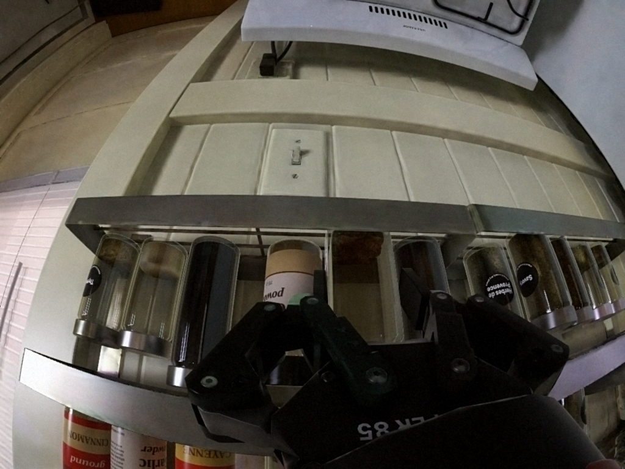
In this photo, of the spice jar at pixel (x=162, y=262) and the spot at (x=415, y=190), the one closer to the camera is the spice jar at pixel (x=162, y=262).
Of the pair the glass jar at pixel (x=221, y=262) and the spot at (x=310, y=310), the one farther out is the glass jar at pixel (x=221, y=262).
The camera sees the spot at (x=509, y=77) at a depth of 41.2cm.
